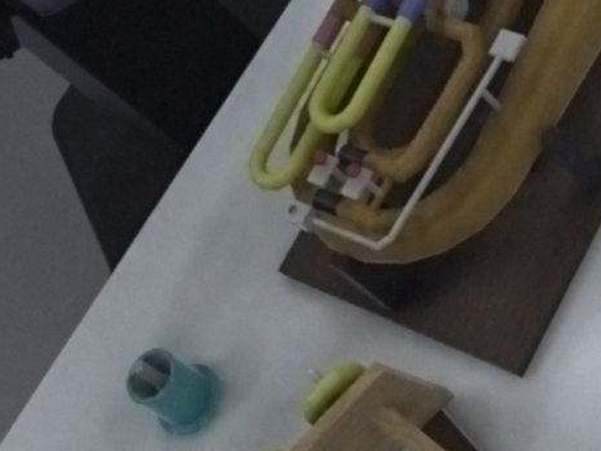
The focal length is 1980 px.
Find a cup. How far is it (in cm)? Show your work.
Pixel: (187, 398)
Endpoints: (140, 354), (209, 420)
Apparent size = sqrt((209 - 140)^2 + (420 - 354)^2) = 95 px
Physical size: about 7.0 cm
Depth = focal length * physical size / apparent size = 1980 * 7.0 / 95 = 145.9 cm
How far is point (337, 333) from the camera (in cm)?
142.8
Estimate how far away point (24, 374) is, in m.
2.60
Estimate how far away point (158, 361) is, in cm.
144.0
